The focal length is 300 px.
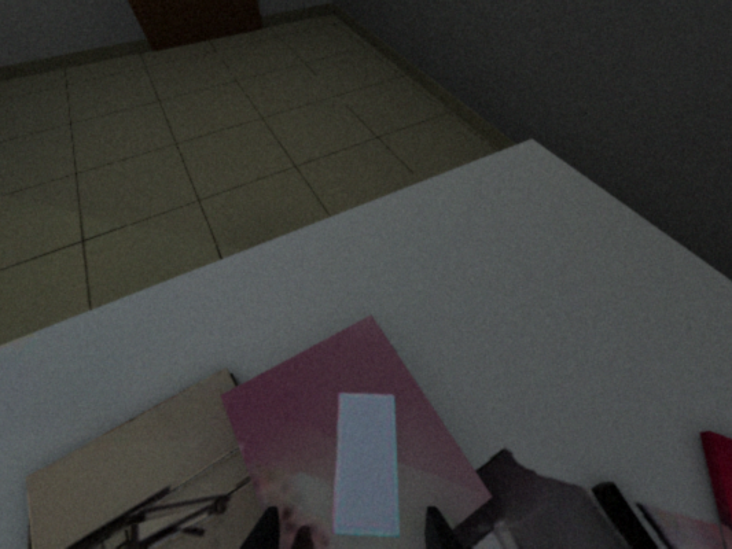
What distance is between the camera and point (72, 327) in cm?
20.1

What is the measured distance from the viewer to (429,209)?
26.9cm

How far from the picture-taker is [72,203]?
127.5 centimetres

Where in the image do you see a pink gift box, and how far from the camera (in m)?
[297, 474], 0.122 m

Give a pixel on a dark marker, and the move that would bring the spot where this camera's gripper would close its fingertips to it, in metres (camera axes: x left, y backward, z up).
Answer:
(628, 527), offset (-0.130, -0.049, -0.039)

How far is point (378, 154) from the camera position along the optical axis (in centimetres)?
150.6

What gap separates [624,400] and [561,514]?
0.080 m

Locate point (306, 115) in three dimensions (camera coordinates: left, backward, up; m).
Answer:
(0.335, -1.667, 0.886)

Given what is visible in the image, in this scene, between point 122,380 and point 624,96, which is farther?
point 624,96

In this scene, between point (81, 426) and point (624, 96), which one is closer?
point (81, 426)

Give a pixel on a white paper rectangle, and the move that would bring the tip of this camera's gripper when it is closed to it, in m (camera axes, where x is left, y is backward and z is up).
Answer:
[376, 509], offset (-0.009, -0.017, -0.009)

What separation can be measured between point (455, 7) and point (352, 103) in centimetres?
64.7

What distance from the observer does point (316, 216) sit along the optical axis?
127.9 cm

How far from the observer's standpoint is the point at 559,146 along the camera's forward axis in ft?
4.229

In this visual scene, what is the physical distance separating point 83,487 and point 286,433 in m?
0.113

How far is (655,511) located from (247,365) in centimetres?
23.6

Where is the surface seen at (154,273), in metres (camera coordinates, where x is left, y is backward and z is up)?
(0.800, -1.103, 0.003)

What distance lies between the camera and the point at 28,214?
48.63 inches

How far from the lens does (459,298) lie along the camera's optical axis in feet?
0.733

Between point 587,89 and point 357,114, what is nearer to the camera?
point 587,89
